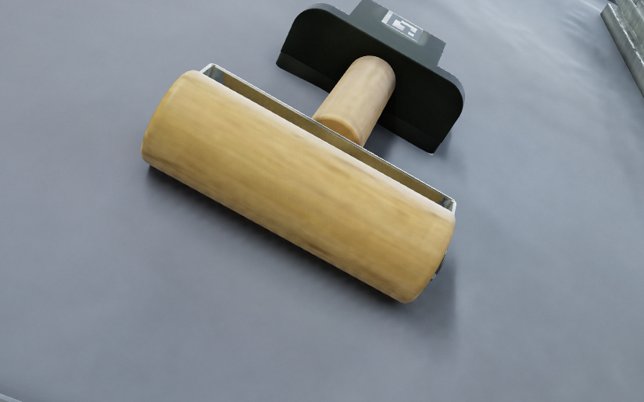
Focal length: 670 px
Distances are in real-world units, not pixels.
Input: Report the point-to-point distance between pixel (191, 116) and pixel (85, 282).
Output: It's about 69 millimetres.
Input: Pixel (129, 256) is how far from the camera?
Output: Approximately 233 millimetres.
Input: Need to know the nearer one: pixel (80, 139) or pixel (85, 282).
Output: Pixel (85, 282) is closest.
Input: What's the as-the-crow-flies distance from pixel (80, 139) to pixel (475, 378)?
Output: About 180 millimetres.
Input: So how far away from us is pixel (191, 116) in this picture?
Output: Estimated at 246 millimetres.
